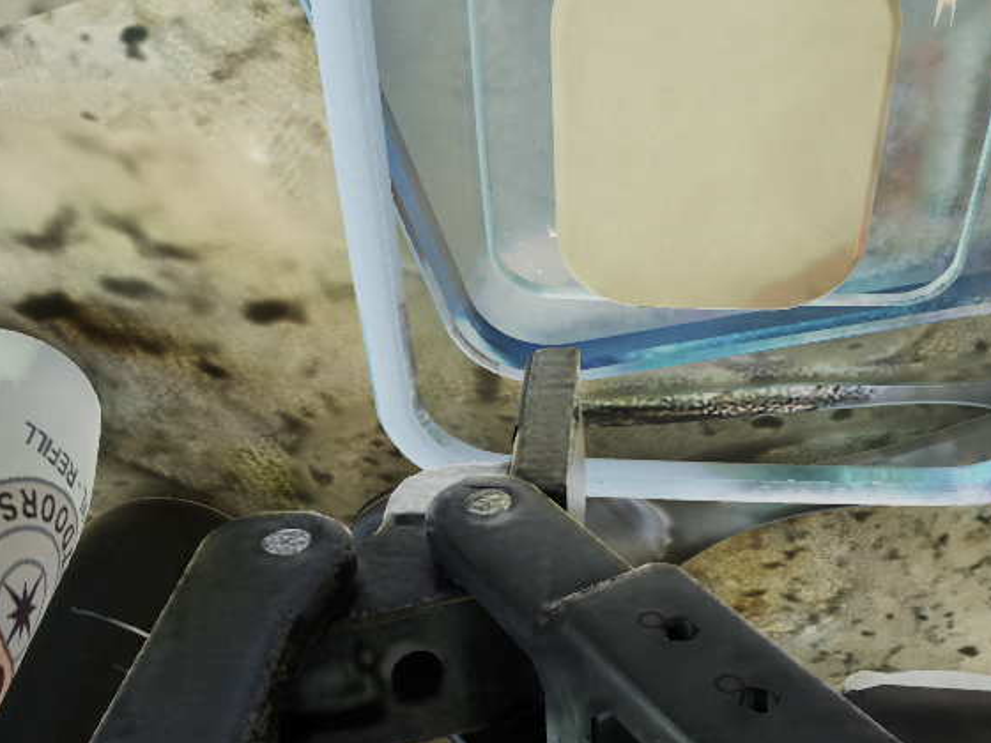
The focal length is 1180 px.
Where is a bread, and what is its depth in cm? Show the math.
Pixel: (655, 103)
Endpoints: (552, 101), (889, 106)
Size in the image = √((889 − 552)² + (106 − 101)²) = 337 px
Real size ≈ 6.7 cm
Distance from the camera = focal length × real size ÷ size in the image = 1180 × 6.7 ÷ 337 = 23.5 cm
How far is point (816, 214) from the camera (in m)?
0.251
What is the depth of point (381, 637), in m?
0.109
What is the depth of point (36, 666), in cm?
31.1
